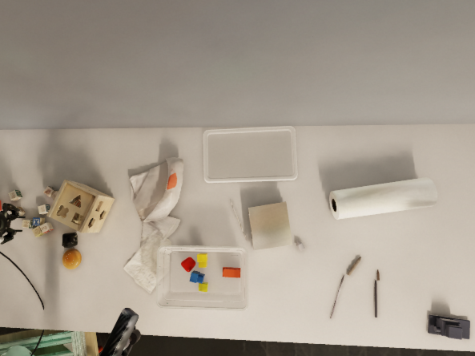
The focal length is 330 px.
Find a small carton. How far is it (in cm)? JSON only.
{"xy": [268, 216], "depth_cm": 113.3}
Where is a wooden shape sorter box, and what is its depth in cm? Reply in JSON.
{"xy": [90, 199], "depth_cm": 113.1}
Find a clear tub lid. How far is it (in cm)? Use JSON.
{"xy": [239, 155], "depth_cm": 122.6}
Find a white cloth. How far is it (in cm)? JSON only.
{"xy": [149, 238], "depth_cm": 122.3}
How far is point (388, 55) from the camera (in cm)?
71.8
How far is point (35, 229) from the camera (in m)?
1.242
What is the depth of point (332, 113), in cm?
108.3
